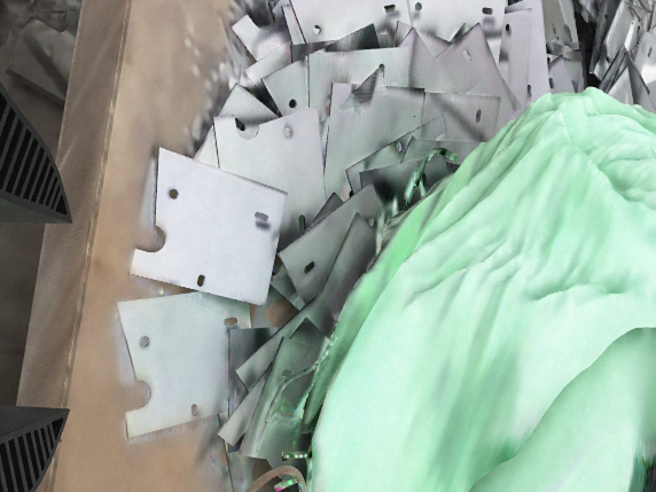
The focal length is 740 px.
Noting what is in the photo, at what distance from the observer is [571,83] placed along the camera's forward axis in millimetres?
476

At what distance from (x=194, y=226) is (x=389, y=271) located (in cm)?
9.9

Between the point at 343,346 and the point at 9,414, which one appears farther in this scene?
the point at 343,346

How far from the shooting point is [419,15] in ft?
1.312

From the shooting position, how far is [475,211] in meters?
0.309

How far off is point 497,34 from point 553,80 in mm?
67

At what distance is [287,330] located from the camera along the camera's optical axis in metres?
0.354

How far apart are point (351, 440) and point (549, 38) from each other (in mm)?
293

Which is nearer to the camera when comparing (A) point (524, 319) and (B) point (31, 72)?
(A) point (524, 319)

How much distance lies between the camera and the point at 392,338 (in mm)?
298

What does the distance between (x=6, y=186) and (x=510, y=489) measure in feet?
0.720

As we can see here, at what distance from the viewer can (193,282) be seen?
332 millimetres

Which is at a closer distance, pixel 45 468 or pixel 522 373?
pixel 45 468

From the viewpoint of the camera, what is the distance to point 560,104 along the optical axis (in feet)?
1.051

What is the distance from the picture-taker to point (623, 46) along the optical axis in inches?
20.27

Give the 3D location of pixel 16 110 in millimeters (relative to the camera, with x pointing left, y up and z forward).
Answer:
(63, 27, 150)

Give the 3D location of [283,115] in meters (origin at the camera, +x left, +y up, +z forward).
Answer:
(0.022, 0.065, 0.367)

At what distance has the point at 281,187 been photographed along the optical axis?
364mm

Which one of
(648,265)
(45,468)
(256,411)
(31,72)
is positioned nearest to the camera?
(45,468)

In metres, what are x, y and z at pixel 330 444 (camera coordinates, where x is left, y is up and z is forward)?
(-0.001, -0.083, 0.309)

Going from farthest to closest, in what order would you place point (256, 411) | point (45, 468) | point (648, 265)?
point (256, 411), point (648, 265), point (45, 468)

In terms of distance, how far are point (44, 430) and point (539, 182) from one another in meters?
0.211

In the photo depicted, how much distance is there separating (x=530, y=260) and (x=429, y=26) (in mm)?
174
